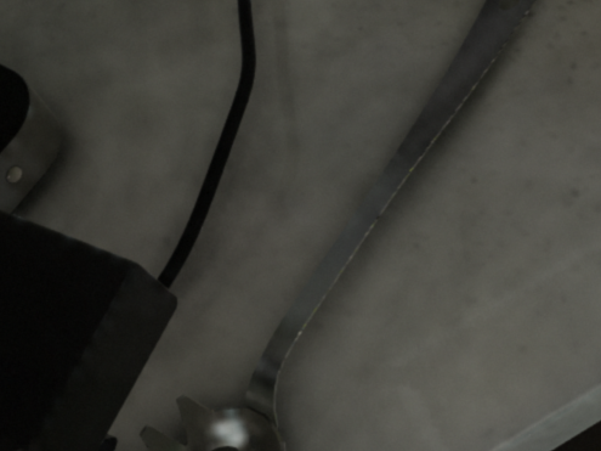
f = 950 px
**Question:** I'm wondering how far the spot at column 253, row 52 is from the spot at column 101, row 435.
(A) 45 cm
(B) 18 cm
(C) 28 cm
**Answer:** (C) 28 cm

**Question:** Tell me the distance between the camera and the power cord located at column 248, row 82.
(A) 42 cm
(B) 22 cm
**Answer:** (A) 42 cm

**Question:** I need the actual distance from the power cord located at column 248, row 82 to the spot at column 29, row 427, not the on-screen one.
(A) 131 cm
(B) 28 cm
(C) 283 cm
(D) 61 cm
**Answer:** (B) 28 cm

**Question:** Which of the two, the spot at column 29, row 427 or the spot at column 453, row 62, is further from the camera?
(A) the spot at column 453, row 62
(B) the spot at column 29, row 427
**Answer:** (A) the spot at column 453, row 62

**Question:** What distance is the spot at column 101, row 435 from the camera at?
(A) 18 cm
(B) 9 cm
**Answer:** (A) 18 cm

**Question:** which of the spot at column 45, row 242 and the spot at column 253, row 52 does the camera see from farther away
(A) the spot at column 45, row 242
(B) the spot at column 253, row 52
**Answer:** (B) the spot at column 253, row 52

